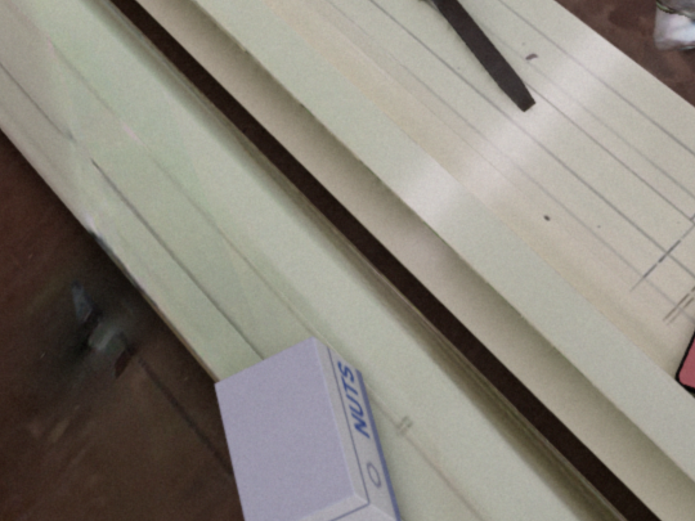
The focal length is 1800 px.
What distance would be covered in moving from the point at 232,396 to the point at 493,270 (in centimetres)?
20.9

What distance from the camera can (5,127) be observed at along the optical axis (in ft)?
5.295

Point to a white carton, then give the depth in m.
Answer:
[339, 479], 1.215 m

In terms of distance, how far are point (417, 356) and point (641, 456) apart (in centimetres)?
19.5

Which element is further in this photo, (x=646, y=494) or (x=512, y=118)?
(x=512, y=118)

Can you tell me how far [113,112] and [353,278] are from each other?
31.4cm

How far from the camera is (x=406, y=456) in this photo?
1.286 meters

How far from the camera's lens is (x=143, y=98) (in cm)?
155.1

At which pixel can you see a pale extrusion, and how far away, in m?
(220, 347), 1.401 m

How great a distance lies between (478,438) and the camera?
1.264m

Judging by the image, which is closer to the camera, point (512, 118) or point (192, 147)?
point (512, 118)

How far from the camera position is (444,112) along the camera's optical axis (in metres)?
1.394

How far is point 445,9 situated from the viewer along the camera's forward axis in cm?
142.4

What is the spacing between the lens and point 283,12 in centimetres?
151.7

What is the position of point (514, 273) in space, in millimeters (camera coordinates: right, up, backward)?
(114, -9, -1228)

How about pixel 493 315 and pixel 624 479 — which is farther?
pixel 493 315

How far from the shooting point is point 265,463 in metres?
1.248

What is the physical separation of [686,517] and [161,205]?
539 mm

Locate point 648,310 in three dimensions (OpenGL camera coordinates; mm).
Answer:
(208, -35, -1243)
